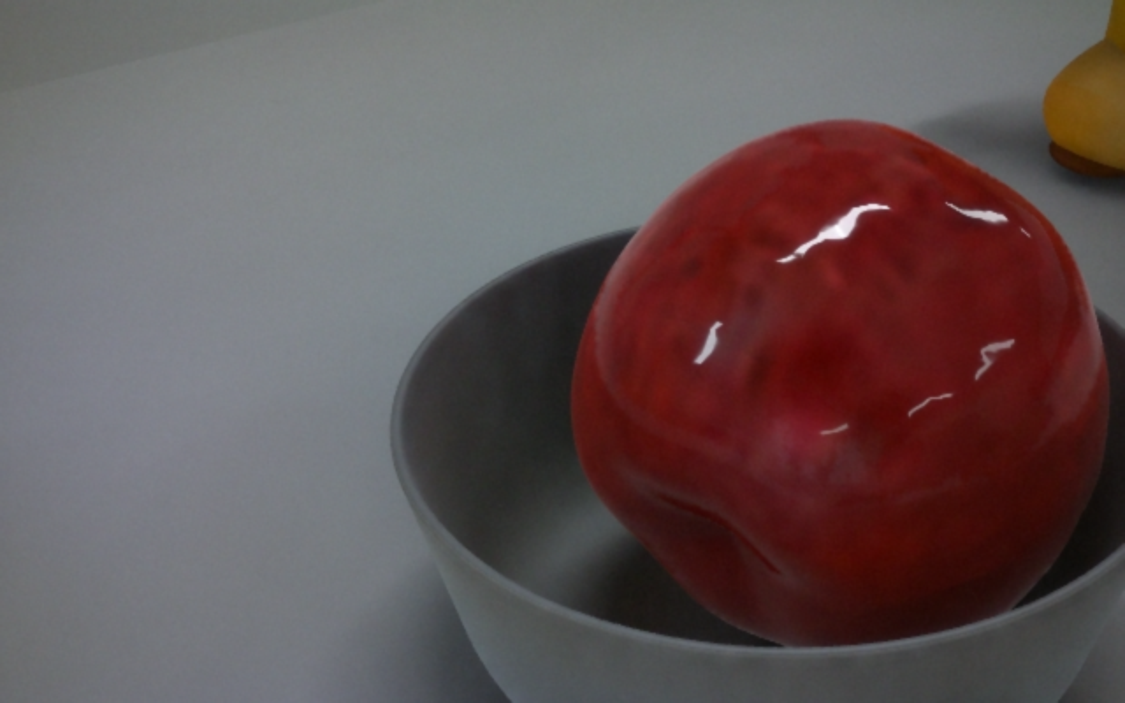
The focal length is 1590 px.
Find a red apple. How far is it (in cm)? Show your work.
Location: (839, 362)
Edge pixels: (646, 221), (1054, 561)
Apparent span = sqrt((1054 - 646)^2 + (561 - 221)^2) = 531 px
Real span ≈ 7.7 cm
Distance from the camera = focal length * real span / apparent span = 1590 * 7.7 / 531 = 23.1 cm
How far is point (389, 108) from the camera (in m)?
0.47
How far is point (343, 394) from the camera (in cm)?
34.0
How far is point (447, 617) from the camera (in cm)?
27.8
